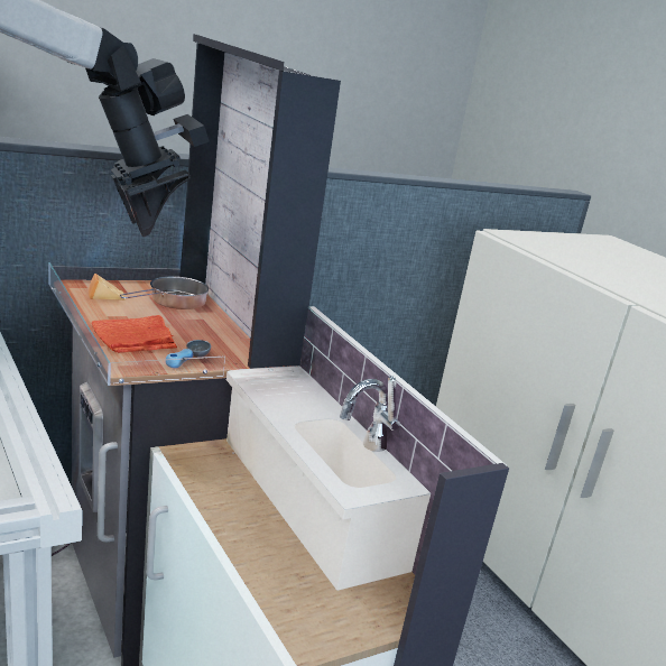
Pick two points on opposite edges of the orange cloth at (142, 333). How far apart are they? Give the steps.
Physical span ≈ 10.7 cm
Endpoints: (99, 337), (170, 331)
Apparent span = √((170 - 99)² + (337 - 331)²) = 71 px
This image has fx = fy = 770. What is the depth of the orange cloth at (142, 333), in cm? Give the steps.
Distance from the camera = focal length · physical span / apparent span = 770 · 10.7 / 71 = 116.0 cm
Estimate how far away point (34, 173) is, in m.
1.309
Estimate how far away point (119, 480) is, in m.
1.151
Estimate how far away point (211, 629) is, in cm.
98.8
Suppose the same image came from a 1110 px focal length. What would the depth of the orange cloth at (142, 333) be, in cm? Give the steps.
Distance from the camera = focal length · physical span / apparent span = 1110 · 10.7 / 71 = 167.3 cm
